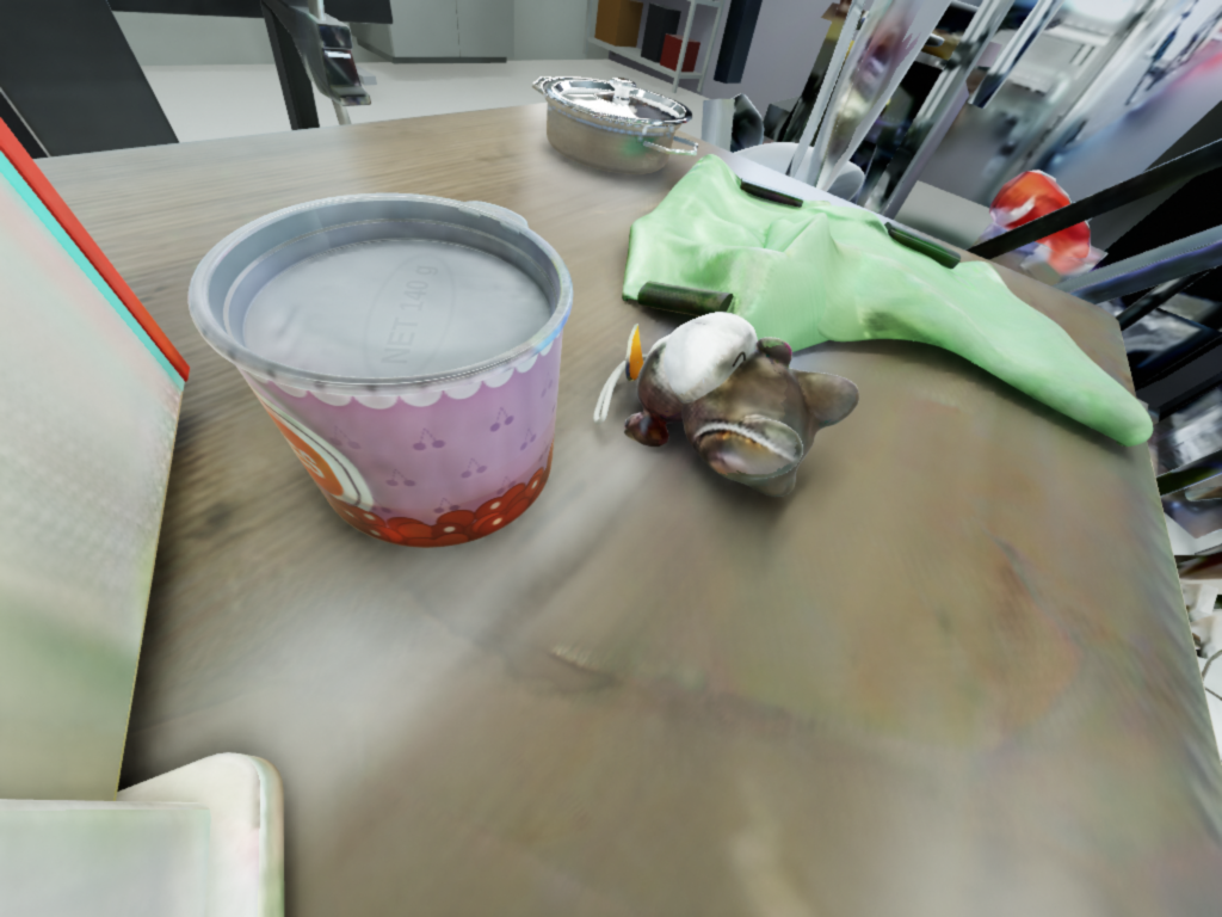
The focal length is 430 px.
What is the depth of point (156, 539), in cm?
8.6
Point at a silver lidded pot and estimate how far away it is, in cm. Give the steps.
Location: (575, 94)
Edges: (549, 84), (692, 113)
Size in the image = √((692 − 549)² + (113 − 84)²) = 146 px
Actual size ≈ 9.7 cm
Depth = focal length × actual size / size in the image = 430 × 9.7 / 146 = 28.6 cm
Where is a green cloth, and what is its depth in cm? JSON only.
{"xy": [809, 288], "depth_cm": 17.4}
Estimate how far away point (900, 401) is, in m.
0.180
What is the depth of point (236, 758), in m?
0.069
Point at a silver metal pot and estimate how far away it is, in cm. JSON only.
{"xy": [633, 143], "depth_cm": 27.3}
